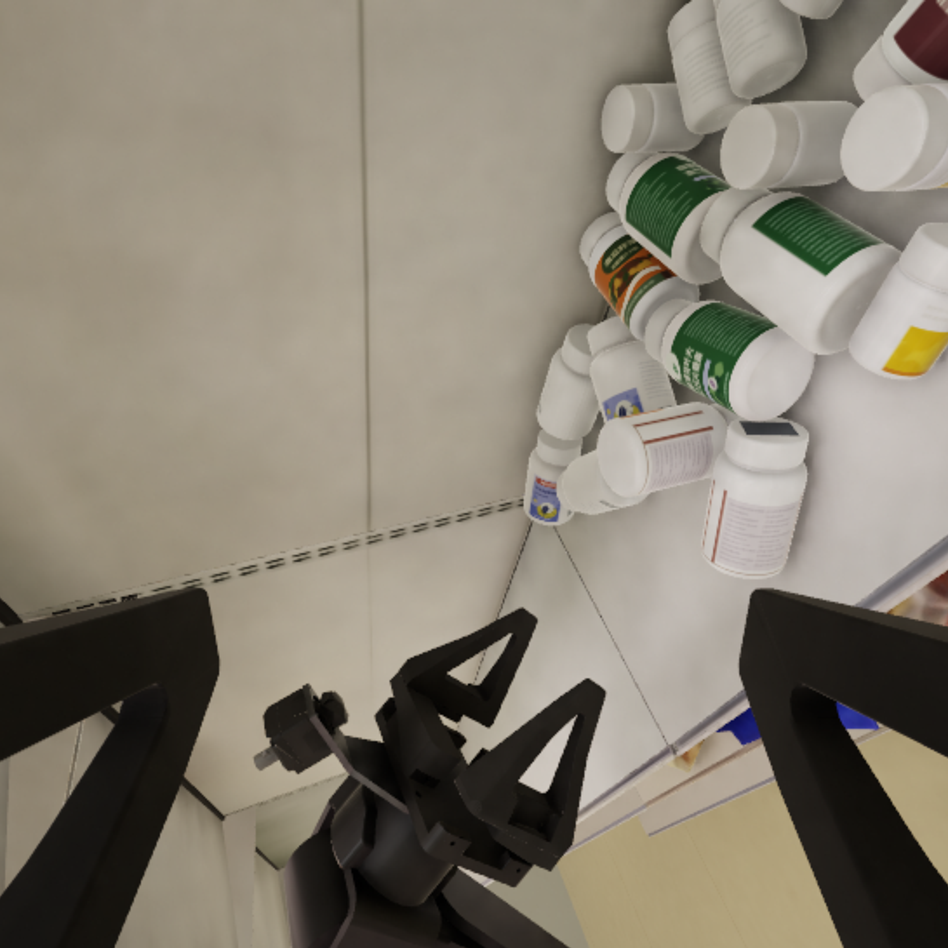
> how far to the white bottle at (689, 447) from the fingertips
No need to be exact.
Around 0.29 m
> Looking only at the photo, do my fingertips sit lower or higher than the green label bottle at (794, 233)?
Lower
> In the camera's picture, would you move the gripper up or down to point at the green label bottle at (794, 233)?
Up
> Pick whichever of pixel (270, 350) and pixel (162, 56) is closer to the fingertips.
Pixel (162, 56)
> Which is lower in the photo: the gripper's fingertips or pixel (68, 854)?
Pixel (68, 854)
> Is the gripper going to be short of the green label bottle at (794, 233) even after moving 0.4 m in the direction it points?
No
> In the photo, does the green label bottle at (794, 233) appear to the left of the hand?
No
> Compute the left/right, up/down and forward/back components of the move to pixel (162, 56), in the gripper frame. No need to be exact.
0.13 m to the left / 0.13 m up / 0.24 m forward
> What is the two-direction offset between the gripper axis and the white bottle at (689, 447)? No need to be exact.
0.12 m to the right / 0.05 m down
